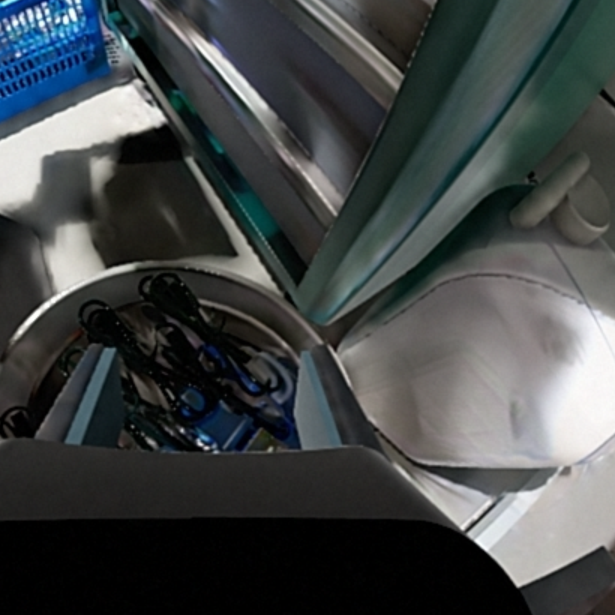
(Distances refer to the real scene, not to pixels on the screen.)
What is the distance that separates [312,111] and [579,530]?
2.941 ft

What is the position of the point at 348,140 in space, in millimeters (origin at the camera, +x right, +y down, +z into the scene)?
(33, -121, 304)

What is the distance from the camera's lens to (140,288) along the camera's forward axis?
1.085 ft

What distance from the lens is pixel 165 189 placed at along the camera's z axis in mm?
716

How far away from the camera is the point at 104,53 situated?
71.1cm

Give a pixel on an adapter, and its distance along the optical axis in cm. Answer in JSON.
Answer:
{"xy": [287, 386], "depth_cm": 31.6}

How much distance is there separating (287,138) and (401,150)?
0.538 ft

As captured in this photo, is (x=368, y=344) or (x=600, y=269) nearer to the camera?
(x=600, y=269)

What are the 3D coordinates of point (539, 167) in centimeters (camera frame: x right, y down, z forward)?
(40.4, -20.8, 64.7)

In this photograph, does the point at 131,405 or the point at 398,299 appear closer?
the point at 131,405

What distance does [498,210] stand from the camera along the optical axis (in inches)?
13.45

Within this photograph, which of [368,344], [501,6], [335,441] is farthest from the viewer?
[368,344]

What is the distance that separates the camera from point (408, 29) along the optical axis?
0.648 feet

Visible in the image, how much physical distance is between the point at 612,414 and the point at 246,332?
0.321 m

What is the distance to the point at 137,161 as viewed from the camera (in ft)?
2.364

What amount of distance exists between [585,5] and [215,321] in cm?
34.6

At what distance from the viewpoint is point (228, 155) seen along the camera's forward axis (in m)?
0.522

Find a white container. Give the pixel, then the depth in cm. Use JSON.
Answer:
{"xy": [564, 336], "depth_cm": 29.4}

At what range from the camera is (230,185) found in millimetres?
525
